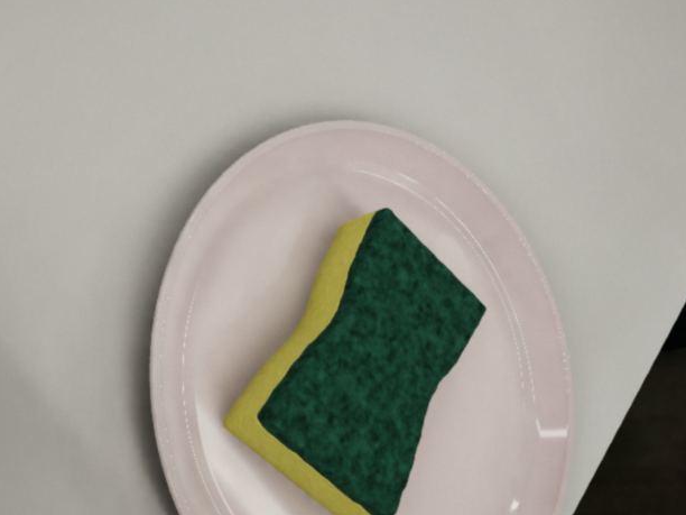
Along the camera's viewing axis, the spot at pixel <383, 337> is 28.8 centimeters out.
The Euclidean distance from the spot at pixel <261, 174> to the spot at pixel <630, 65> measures 26.4 centimeters.
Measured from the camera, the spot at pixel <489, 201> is 35.8 centimeters away.
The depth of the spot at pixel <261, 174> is 30.0 centimeters.
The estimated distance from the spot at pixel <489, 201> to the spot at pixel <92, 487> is 18.8 centimeters.
